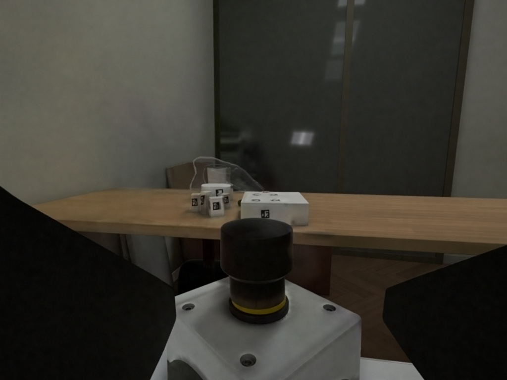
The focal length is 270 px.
What's the lateral misalignment of point (x=282, y=296) relative to the jaws?
=> right 0.6 cm
Does the ray from the fingers go within 2.6 cm of point (x=245, y=222)? Answer yes or no.
=> yes
Give the two-axis move, ignoring depth, that centers the gripper on point (x=180, y=359).
=> left 4.6 cm, then down 6.1 cm
